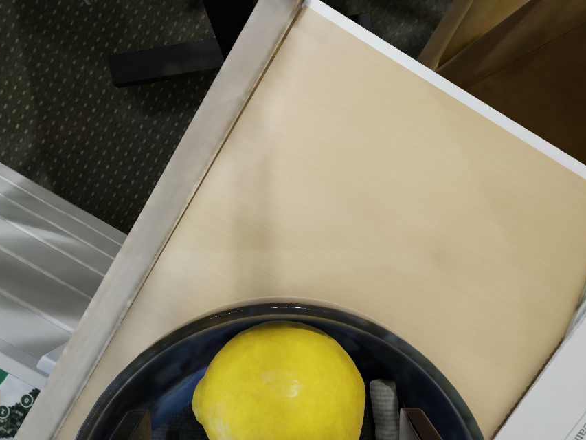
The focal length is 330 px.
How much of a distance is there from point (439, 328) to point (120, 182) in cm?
86.2

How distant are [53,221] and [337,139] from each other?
583mm

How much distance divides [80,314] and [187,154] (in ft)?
1.02

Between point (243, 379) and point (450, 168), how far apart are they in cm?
15.8

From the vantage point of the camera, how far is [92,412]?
12.9 centimetres

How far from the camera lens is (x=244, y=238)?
0.19 metres

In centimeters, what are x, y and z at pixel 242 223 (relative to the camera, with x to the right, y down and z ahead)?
(-3.0, 0.2, 19.2)

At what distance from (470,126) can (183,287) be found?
190mm

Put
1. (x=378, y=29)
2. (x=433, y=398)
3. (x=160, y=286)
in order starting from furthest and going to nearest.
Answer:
1. (x=378, y=29)
2. (x=160, y=286)
3. (x=433, y=398)

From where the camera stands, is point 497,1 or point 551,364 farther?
point 497,1

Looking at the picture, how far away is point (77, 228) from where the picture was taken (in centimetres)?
59.0

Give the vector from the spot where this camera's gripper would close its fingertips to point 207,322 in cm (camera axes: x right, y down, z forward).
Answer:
(-2.7, -3.2, 0.3)

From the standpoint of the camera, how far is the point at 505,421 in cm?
20.9

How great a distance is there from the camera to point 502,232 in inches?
7.90

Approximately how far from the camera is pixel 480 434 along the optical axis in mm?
138

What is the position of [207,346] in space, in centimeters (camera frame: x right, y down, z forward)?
(-4.6, 6.8, 17.6)

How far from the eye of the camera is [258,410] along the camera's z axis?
0.12 metres

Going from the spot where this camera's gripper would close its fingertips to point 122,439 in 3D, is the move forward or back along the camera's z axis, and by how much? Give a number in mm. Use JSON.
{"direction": "back", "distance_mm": 32}

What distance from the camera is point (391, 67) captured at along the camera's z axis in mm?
190

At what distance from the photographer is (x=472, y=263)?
0.660 ft

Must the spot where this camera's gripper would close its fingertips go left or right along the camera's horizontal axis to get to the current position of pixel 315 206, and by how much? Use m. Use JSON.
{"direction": "right", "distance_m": 0.020}

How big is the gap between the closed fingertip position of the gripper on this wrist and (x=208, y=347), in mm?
62

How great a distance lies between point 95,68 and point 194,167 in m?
0.87

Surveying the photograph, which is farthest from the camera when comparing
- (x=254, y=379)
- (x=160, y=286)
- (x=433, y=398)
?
(x=160, y=286)

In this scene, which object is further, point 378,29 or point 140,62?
point 378,29

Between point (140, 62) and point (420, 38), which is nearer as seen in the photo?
point (140, 62)

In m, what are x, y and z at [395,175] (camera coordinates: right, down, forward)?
(0.059, -0.026, 0.195)
